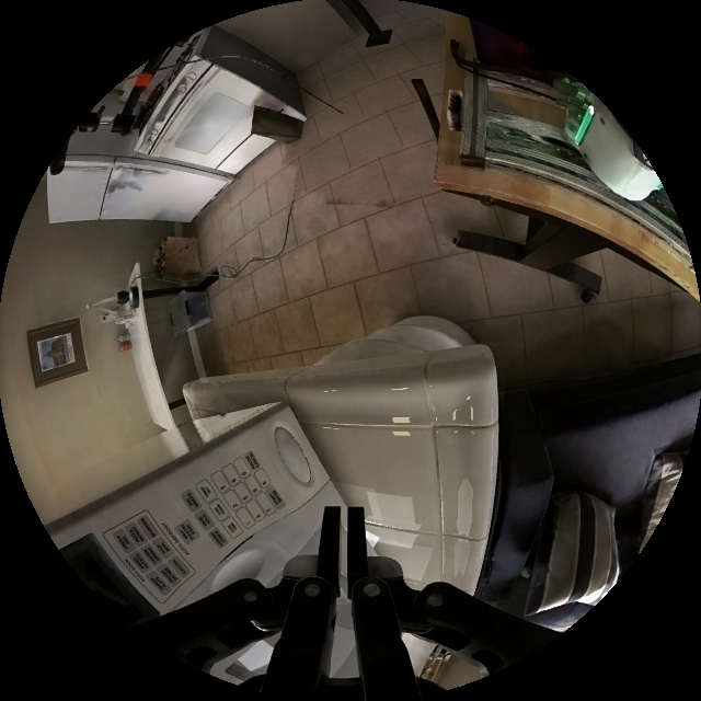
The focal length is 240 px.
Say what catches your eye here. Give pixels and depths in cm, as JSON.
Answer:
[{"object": "striped pillow", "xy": [565, 505], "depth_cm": 44.2}, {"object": "dark olive container", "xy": [290, 131], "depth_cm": 103.7}]

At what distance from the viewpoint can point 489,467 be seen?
16.8cm

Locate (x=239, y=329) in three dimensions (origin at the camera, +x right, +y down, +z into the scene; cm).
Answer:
(-86.5, -16.6, 175.8)

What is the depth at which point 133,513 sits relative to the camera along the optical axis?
0.089m

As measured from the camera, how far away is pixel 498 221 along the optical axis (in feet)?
2.628

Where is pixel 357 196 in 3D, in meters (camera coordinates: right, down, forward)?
(0.036, -0.788, 1.077)

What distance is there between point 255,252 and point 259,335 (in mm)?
590

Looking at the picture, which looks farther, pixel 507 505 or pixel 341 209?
pixel 341 209

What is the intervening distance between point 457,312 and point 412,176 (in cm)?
68.1

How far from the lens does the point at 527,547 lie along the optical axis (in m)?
0.443

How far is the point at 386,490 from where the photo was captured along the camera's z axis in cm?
23.2

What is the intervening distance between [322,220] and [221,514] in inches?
53.47

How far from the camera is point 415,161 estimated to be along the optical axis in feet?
2.919

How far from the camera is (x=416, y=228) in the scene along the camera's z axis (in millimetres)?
987

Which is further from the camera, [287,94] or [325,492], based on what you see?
[287,94]

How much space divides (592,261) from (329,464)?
1.224 metres

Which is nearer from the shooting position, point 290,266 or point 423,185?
point 423,185

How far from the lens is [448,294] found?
99.5cm
